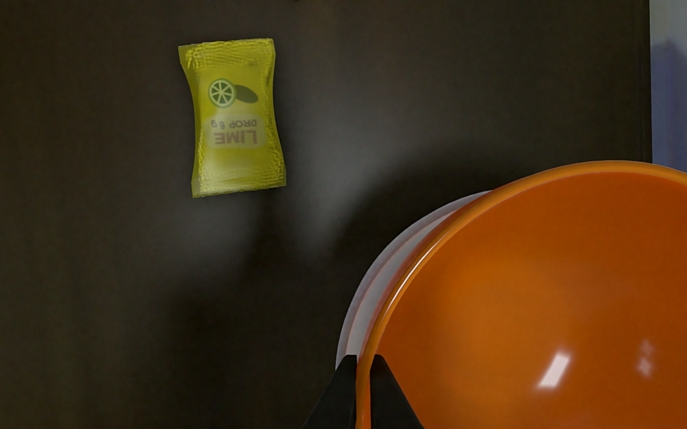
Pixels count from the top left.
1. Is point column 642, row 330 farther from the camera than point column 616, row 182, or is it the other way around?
Point column 642, row 330.
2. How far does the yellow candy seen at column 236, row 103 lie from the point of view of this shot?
16.0 cm.
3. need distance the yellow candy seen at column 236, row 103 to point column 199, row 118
1.5 cm.
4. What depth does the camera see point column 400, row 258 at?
16.5 cm.
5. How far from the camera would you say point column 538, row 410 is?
14.4 cm.
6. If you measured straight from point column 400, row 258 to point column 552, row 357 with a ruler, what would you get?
6.4 cm.
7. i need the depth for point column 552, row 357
14.7 cm.
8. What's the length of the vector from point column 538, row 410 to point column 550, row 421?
0.5 cm.
